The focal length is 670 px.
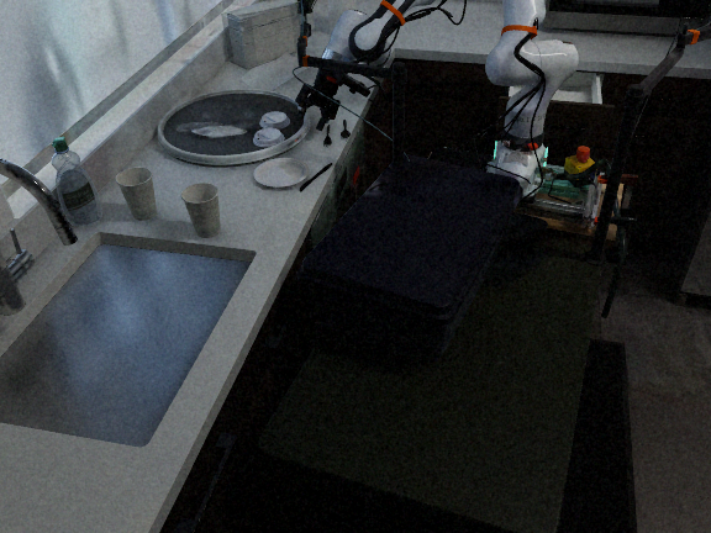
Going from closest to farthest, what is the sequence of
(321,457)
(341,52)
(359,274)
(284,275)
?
1. (321,457)
2. (359,274)
3. (284,275)
4. (341,52)

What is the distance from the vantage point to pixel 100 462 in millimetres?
1156

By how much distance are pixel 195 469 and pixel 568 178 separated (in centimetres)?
125.1

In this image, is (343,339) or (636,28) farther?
(636,28)

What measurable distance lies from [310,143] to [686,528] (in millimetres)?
1573

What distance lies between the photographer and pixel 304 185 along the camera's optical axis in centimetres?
180.6

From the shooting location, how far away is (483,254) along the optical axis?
1.532 metres

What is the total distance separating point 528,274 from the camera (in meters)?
1.728

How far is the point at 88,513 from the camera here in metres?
1.082

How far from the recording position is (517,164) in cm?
186.3

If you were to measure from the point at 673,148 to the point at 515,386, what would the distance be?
5.163 feet

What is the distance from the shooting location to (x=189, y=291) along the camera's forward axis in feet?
5.081

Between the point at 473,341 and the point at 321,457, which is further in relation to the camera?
the point at 473,341

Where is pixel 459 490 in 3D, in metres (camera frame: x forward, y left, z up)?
(1.243, -0.196, -0.420)

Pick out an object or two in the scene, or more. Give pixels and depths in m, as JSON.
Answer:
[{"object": "round tray", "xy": [230, 153], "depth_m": 1.912}, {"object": "white plate", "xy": [286, 169], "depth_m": 1.875}, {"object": "dish soap bottle", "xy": [80, 211], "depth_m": 1.670}]

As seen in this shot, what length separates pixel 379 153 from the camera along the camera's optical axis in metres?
2.575

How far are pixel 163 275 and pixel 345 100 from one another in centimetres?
93.2

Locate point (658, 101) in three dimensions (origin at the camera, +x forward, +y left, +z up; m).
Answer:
(2.427, -1.125, 0.612)
